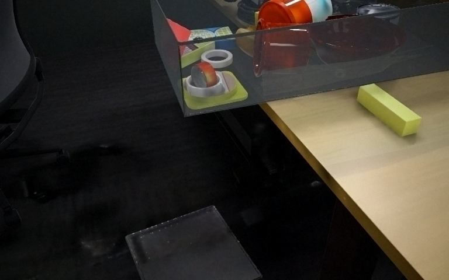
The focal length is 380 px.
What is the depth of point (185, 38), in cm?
62.5
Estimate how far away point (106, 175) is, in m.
1.716
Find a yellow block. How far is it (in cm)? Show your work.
Position in the image: (390, 111)
Endpoints: (359, 89), (417, 131)
Apparent size = √((417 − 359)² + (131 − 89)²) = 72 px
Real size ≈ 10.2 cm
Depth = focal length × real size ÷ apparent size = 380 × 10.2 ÷ 72 = 53.8 cm
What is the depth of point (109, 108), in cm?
217.0
